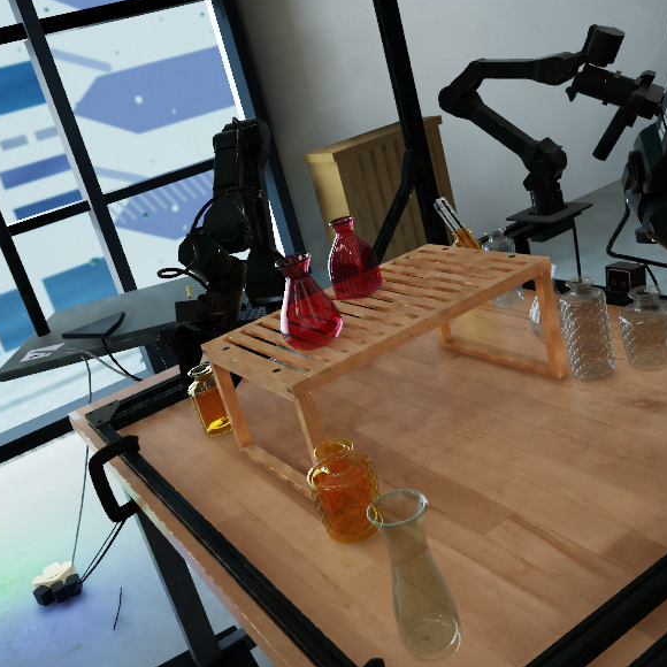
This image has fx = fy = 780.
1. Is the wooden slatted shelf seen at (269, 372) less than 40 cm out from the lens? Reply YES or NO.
NO
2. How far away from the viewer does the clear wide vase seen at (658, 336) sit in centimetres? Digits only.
97.2
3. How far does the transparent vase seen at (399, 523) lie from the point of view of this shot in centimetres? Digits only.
59.3
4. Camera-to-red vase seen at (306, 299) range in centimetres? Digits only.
88.5
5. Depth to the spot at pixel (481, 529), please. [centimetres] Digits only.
79.3
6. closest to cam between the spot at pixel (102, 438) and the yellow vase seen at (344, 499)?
yellow vase seen at (344, 499)
